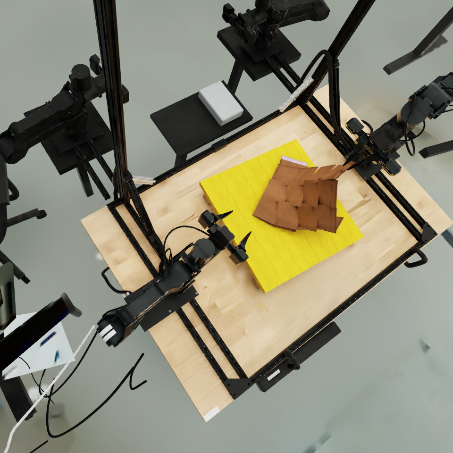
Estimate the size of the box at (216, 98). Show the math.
Actual span ≈ 17.5 cm
Opposite edges: (207, 86), (233, 119)
Span in pixels = √((233 - 207)² + (119 - 86)²) = 42 px
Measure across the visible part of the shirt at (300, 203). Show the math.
Actual span ≈ 22.1 cm
Opposite edges: (294, 232), (309, 167)
Span in pixels = √((309 - 294)² + (232 - 167)²) = 67 px
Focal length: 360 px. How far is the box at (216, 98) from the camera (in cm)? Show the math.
Distance = focal length × actual span / span in pixels = 360 × 17.5 / 42 = 150.0 cm
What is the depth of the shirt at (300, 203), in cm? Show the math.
Distance = focal length × actual span / span in pixels = 360 × 22.1 / 67 = 118.7 cm
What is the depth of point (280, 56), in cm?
158.6
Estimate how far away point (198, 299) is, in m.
1.21
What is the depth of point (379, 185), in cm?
143.7
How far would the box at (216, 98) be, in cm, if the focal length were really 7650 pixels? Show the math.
Distance = focal length × actual span / span in pixels = 7650 × 17.5 / 42 = 3187.5 cm
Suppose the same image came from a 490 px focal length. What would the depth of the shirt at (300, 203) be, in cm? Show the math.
Distance = focal length × actual span / span in pixels = 490 × 22.1 / 67 = 161.6 cm
